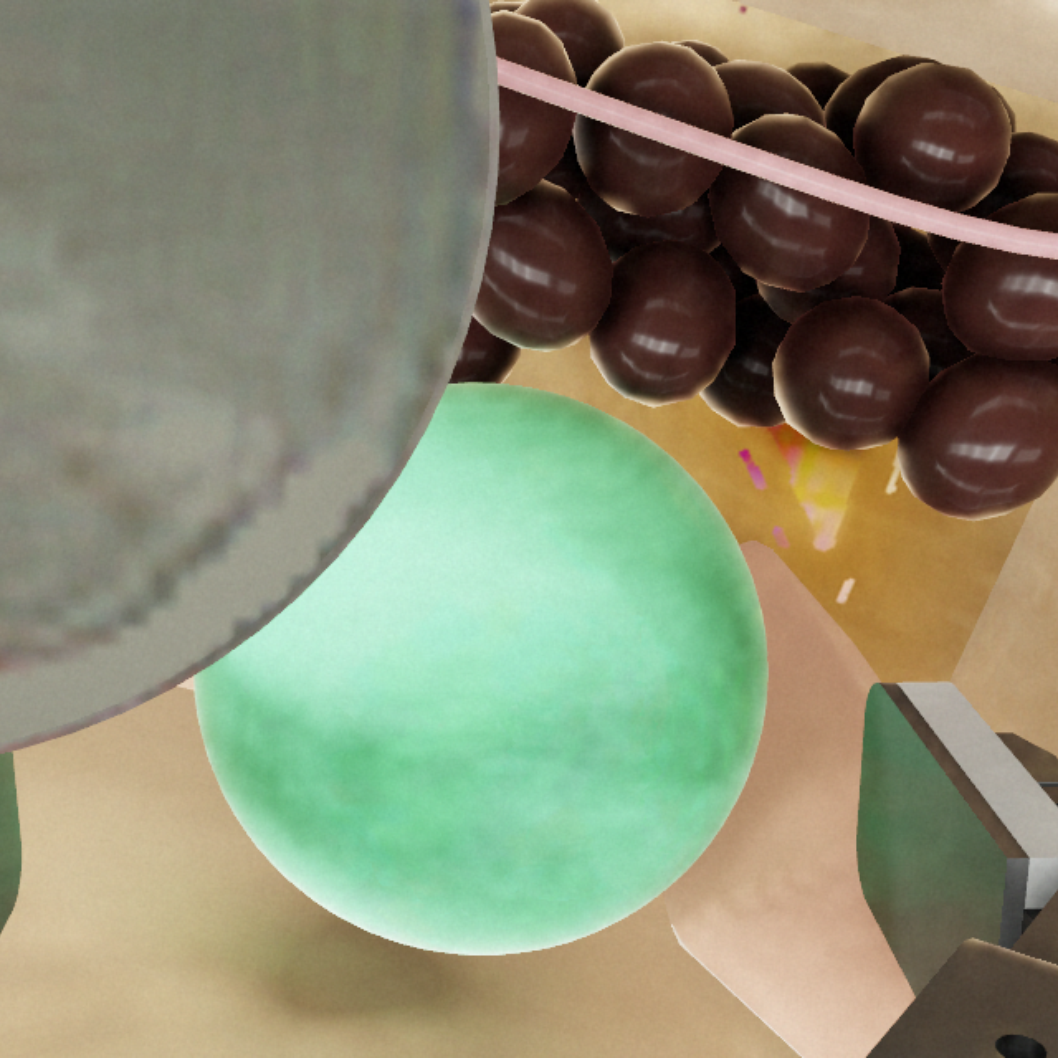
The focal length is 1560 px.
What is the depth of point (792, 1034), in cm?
17.0
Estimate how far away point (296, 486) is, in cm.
8.2
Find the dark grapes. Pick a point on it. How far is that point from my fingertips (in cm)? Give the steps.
Where the fingertips would meet: pixel (438, 761), depth ≈ 15.4 cm
Dark grapes: pixel (921, 343), depth ≈ 18.0 cm
Ahead = object depth - fingertip depth = 18.0 - 15.4 = 2.6 cm
Right of the fingertips ≈ 5.5 cm
Down from the fingertips ≈ -4.4 cm
Total distance = √(ahead² + right² + down²) = √(2.6² + 5.5² + (-4.4)²) = 7.5 cm
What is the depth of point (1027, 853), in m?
0.11
